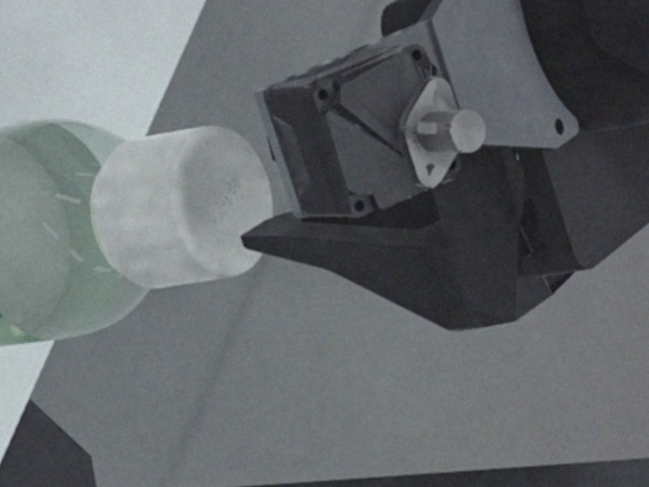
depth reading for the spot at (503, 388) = 7.8 ft
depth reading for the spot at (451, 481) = 3.2 ft
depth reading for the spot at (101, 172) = 2.1 ft
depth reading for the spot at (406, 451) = 7.4 ft
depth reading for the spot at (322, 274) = 7.2 ft
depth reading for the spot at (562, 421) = 8.1 ft
